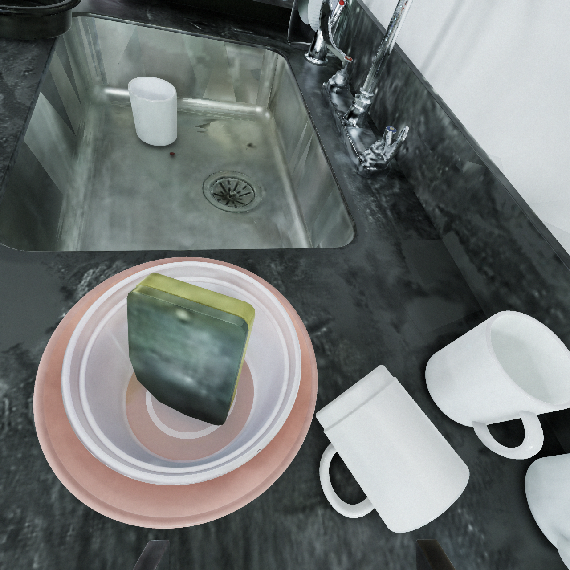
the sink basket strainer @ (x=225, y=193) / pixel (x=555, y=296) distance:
53 centimeters.
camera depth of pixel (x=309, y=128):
54 centimeters.
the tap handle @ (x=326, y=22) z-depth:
56 centimeters.
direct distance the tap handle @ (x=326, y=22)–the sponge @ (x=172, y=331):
63 centimeters.
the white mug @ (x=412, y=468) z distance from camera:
20 centimeters.
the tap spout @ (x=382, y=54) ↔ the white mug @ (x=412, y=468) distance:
50 centimeters.
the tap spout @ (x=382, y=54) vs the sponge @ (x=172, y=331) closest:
The sponge.
